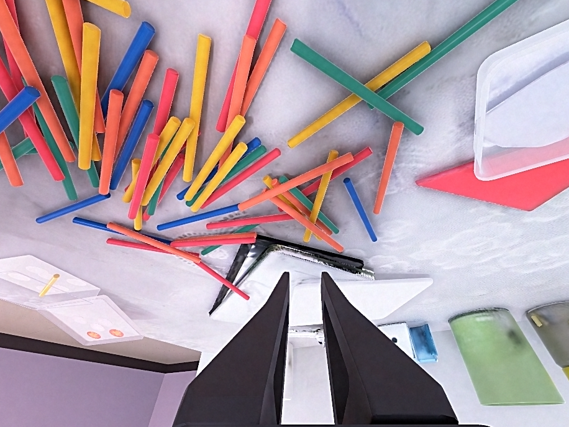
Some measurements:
Operator: How far should the jaws open to grab the green cup at (499, 375)?
Robot: 0.087 meters
Operator: The green stick at (420, 67) is how far from the camera?
Robot: 0.099 meters
Operator: What's the length of the vector from the green cup at (499, 375) to the orange stick at (396, 135)?
Robot: 0.348 meters
